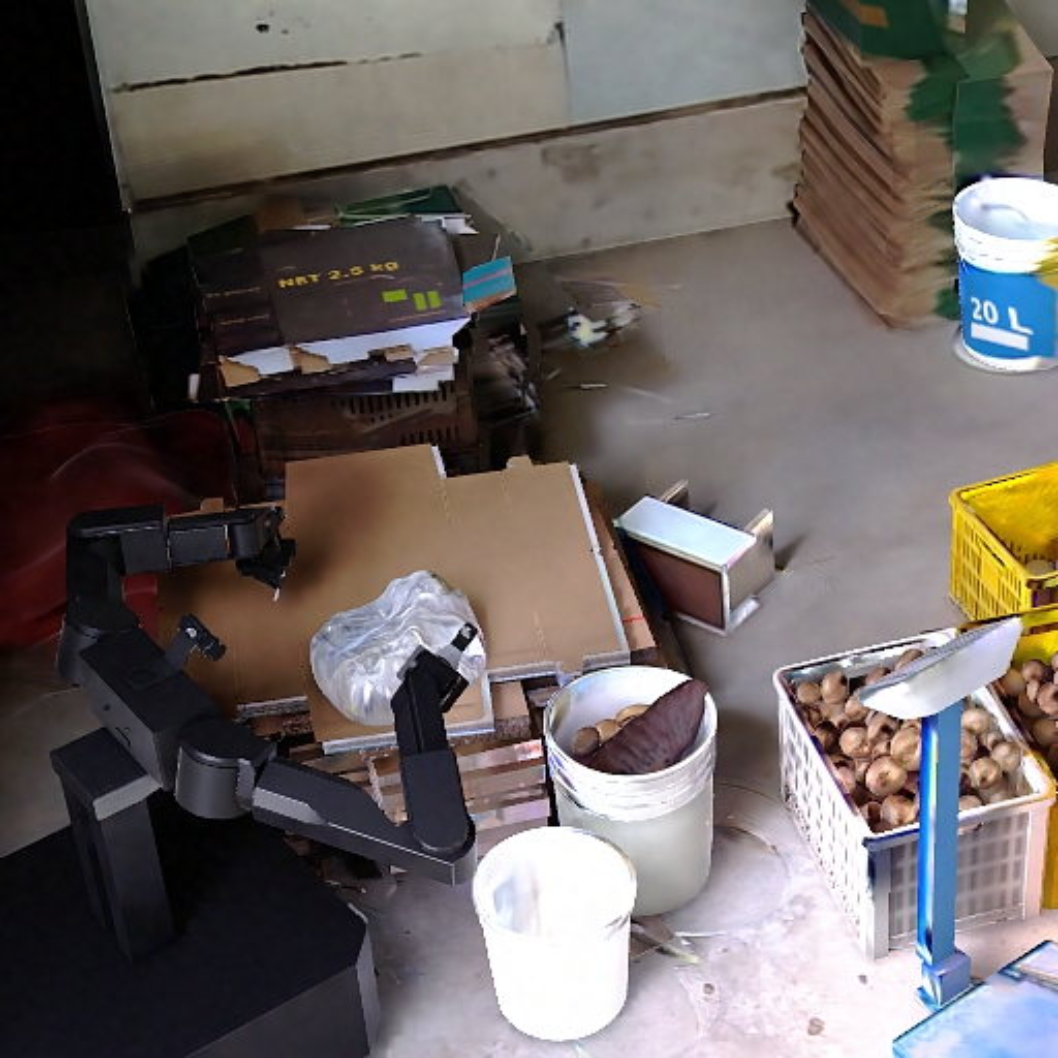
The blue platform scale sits 3.7 meters from the camera.
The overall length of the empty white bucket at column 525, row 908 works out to 0.4 meters.
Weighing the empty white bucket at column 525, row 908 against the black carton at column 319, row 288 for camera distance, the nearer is the empty white bucket.
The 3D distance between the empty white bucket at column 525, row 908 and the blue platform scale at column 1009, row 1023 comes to 0.8 meters.
